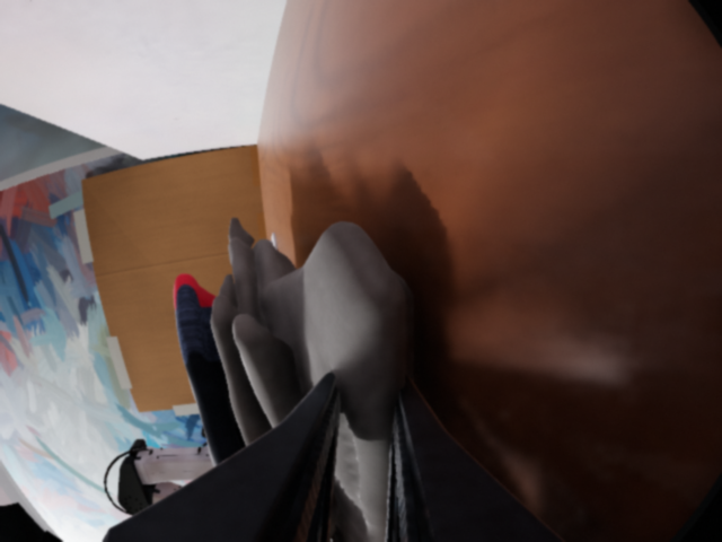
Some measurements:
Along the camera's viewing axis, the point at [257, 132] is 74.6 cm out.
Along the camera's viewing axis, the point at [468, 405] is 7.2 cm out.
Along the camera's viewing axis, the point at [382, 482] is 8.9 cm out.
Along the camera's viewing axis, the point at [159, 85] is 33.5 cm out.
